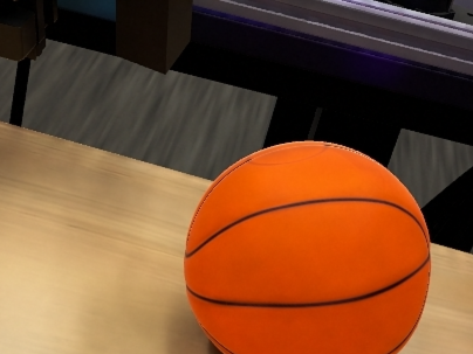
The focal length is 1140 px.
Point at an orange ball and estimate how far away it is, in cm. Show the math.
Pixel: (336, 256)
Endpoints: (184, 264), (430, 264)
Apparent size = 430 - 184 = 246 px
Actual size ≈ 8.5 cm
Distance from the camera = focal length * actual size / apparent size = 1140 * 8.5 / 246 = 39.4 cm
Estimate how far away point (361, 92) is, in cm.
76.4
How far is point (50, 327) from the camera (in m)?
0.415
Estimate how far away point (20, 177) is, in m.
0.504
